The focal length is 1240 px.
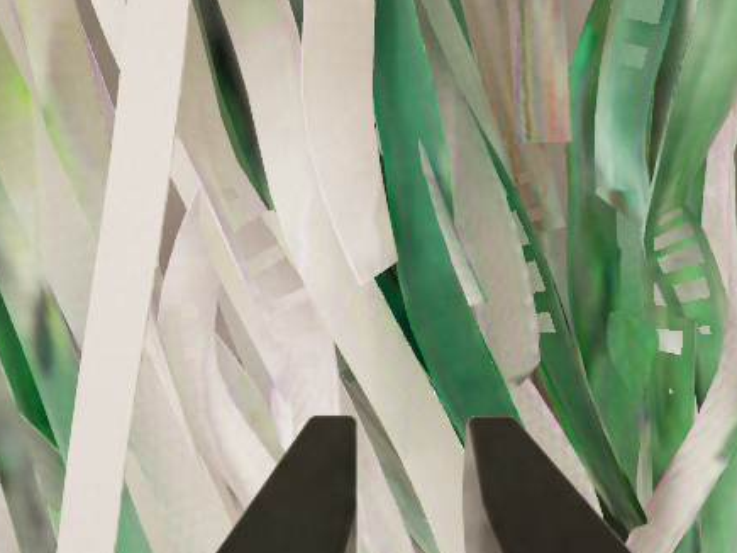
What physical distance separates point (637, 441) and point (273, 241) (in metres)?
0.079

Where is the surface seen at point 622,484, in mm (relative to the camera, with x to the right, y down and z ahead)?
(43, 35, 211)

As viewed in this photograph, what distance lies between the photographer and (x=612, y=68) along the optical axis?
19.4cm

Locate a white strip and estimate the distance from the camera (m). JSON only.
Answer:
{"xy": [119, 335], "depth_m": 0.172}

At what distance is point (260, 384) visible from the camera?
0.203 metres

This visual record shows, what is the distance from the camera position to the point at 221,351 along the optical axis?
0.200 m

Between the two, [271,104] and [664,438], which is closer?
[271,104]

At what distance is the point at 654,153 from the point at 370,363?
0.057 meters

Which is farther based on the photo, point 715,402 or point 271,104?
point 715,402

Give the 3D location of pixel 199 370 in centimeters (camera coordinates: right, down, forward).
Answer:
(-2.7, 1.5, 19.6)

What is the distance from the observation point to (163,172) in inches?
6.55

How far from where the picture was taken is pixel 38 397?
8.10 inches

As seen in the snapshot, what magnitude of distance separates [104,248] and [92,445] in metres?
0.029

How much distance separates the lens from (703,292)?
0.202m

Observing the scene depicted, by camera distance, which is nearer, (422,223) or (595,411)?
(422,223)

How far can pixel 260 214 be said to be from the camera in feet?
0.612

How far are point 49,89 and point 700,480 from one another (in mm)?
122

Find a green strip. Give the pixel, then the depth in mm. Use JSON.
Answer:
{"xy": [688, 270], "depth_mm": 202}

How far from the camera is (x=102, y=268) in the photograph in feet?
0.563
